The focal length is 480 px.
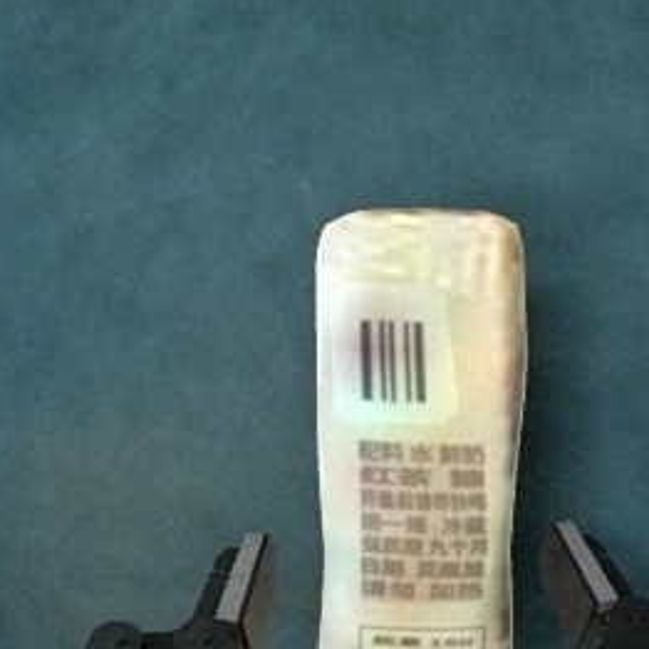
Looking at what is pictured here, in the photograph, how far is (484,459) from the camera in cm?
11.3

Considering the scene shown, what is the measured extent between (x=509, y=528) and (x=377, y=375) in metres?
0.055

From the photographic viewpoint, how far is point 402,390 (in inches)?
4.57

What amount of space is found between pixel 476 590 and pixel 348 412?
0.193ft

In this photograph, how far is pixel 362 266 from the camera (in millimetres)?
120

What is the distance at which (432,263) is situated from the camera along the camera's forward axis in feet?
0.388

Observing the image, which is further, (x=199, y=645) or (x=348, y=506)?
(x=348, y=506)

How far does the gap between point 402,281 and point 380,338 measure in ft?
0.050

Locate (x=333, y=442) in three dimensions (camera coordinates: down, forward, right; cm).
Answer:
(3.0, 11.9, 0.2)

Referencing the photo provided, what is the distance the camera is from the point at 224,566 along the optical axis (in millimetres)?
122

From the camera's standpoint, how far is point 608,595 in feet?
0.300

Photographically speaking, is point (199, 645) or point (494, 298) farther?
point (494, 298)

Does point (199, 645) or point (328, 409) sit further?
point (328, 409)

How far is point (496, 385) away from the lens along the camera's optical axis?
0.114m

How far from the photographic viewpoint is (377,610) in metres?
0.111

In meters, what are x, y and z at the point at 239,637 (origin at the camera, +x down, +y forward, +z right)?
(0.076, 0.098, -0.021)
